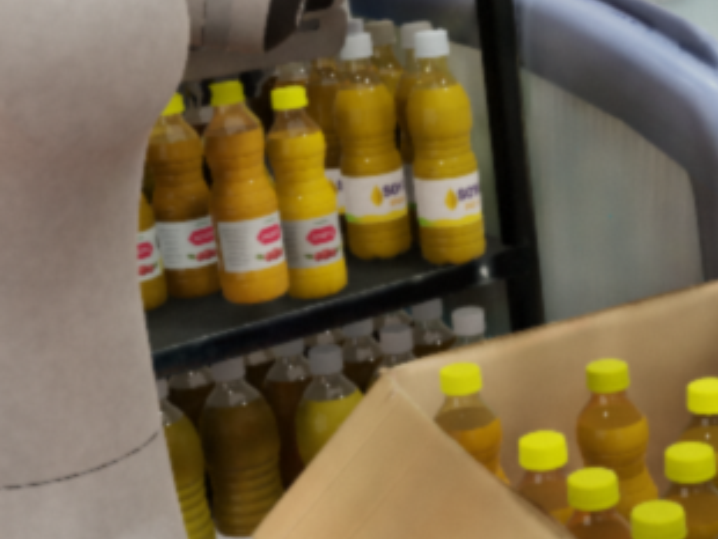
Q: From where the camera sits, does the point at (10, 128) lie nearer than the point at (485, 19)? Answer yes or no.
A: yes
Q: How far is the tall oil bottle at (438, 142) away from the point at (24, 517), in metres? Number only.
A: 0.86
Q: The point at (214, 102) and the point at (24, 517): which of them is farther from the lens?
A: point at (214, 102)
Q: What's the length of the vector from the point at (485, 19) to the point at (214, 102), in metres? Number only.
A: 0.30
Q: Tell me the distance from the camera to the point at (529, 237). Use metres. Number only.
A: 1.54
